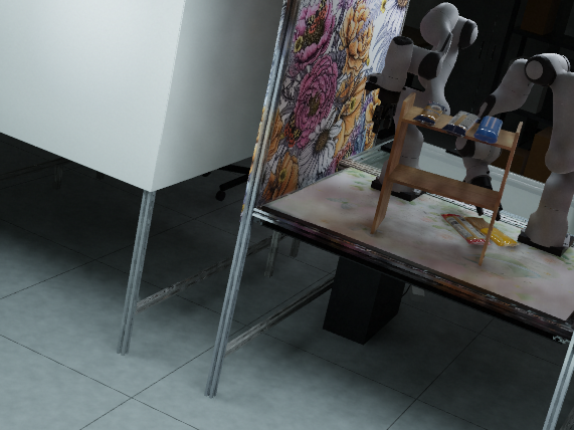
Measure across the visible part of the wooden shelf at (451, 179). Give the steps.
Physical size ≈ 39.8 cm
Endpoints: (388, 161), (502, 194)
Size in pixels = sqrt((502 - 388)^2 + (194 - 161)^2) = 119 px
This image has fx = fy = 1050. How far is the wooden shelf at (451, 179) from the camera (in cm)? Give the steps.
Distance = focal length * physical size / size in pixels = 1050 * 39.8 / 119 = 351.2 cm
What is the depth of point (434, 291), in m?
3.47
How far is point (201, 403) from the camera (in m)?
3.82
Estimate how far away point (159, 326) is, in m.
4.29
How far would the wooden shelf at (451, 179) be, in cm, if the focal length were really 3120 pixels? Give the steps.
Distance = focal length * physical size / size in pixels = 3120 * 39.8 / 119 = 1043.5 cm
